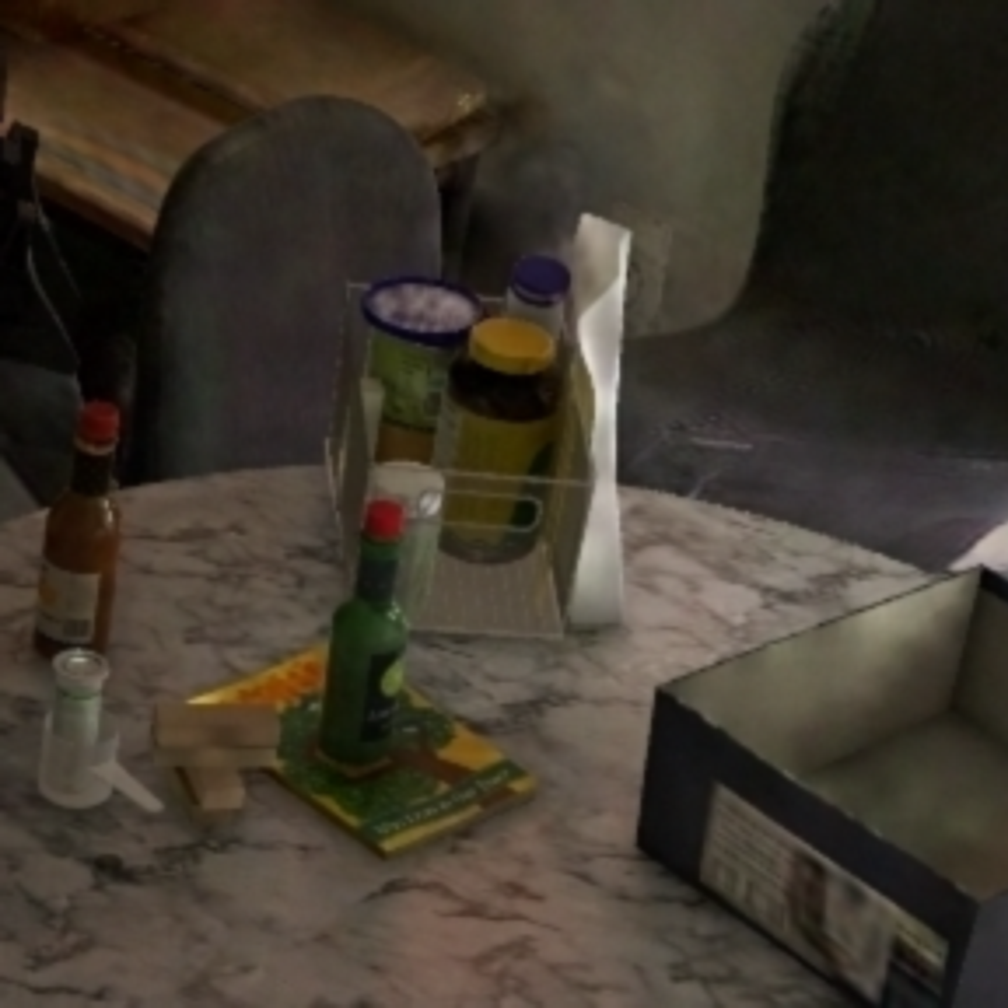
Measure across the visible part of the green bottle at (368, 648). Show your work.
True size ~ 4.7 cm
Edge pixels: (329, 643), (405, 653)
Size in the image = sqrt((405 - 329)**2 + (653 - 643)**2) = 77 px
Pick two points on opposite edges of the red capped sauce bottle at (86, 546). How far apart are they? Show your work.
True size ~ 5.0 cm
Edge pixels: (42, 541), (121, 551)
Size in the image = sqrt((121 - 42)**2 + (551 - 541)**2) = 80 px
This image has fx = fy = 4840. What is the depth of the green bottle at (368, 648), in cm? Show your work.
Depth = focal length * true size / size in the image = 4840 * 4.7 / 77 = 295.4 cm
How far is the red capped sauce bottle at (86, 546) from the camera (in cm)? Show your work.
Depth = focal length * true size / size in the image = 4840 * 5.0 / 80 = 302.5 cm
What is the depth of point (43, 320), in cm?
293.4
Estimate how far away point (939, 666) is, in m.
3.201
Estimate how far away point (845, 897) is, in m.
2.908
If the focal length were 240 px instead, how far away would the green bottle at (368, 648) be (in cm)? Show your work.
Depth = focal length * true size / size in the image = 240 * 4.7 / 77 = 14.6 cm
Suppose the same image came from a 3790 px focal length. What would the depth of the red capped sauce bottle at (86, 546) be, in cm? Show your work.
Depth = focal length * true size / size in the image = 3790 * 5.0 / 80 = 236.9 cm
